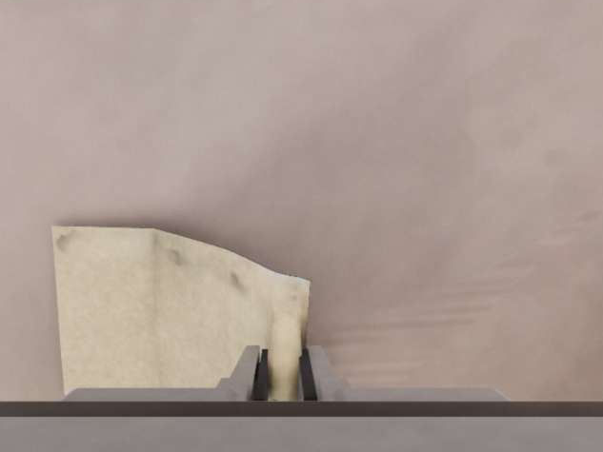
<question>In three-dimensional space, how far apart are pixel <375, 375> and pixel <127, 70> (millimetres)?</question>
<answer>169 mm</answer>
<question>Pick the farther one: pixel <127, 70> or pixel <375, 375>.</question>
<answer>Pixel <375, 375></answer>
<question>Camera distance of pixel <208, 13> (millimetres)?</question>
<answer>196 mm</answer>
